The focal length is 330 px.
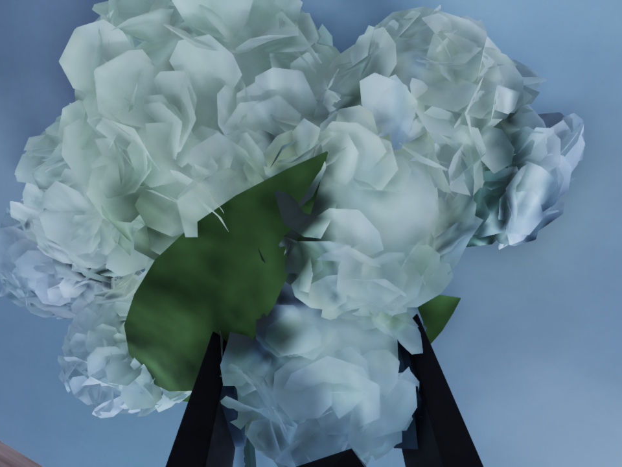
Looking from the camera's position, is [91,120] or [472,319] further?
[472,319]

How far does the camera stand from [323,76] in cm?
8.6

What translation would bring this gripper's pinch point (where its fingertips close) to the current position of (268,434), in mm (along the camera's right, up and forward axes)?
(-12, -21, -38)

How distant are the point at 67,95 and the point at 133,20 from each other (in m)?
0.155

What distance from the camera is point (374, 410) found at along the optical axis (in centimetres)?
7.0

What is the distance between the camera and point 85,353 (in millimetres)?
125

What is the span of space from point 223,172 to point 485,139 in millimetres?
60

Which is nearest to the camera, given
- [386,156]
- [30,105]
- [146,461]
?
[386,156]

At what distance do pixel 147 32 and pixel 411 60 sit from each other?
0.063 m

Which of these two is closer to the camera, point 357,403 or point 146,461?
point 357,403

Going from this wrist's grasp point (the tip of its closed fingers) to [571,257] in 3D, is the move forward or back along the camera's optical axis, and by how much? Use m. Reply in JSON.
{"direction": "forward", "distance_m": 0.034}

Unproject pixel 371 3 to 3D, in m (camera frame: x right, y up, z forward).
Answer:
(0.026, 0.100, 0.145)

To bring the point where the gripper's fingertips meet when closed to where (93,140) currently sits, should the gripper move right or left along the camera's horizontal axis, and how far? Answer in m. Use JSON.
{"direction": "left", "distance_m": 0.055}

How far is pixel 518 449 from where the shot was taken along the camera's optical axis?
0.175m

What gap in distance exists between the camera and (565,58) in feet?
0.447

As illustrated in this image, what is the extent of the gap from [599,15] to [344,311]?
155mm

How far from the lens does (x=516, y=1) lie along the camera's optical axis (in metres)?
0.135

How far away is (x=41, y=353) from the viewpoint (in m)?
0.229

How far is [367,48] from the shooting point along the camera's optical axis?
77mm

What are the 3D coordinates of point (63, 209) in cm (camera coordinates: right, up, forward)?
(-7.9, 0.8, 10.5)

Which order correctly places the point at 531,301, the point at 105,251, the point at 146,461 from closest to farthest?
the point at 105,251
the point at 531,301
the point at 146,461

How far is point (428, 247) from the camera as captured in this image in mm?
69

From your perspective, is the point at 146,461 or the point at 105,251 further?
the point at 146,461

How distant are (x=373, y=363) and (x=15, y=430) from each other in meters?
0.324

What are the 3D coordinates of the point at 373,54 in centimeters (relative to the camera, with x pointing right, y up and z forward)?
(1.4, 4.0, 7.5)

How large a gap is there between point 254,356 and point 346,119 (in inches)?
2.35

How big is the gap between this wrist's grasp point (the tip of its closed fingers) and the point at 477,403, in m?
0.119
